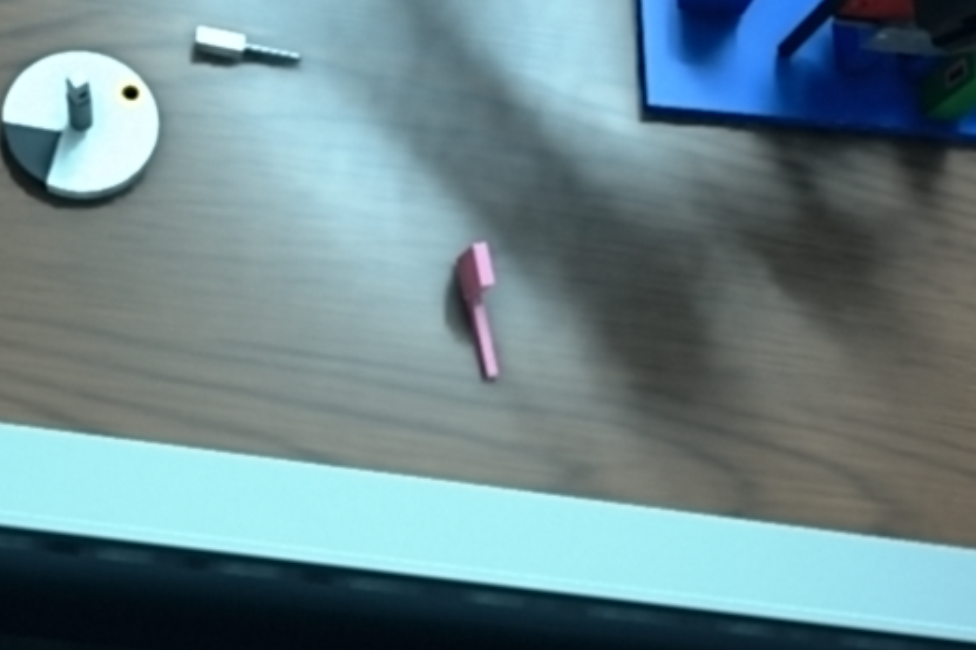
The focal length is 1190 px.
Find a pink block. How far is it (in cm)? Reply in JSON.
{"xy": [472, 261], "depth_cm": 66.0}
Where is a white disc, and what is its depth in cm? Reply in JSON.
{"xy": [81, 121], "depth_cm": 65.2}
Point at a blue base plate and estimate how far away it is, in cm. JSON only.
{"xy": [759, 19], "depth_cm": 74.9}
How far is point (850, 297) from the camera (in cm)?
72.4
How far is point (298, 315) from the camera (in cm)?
66.8
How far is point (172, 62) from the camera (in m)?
0.693
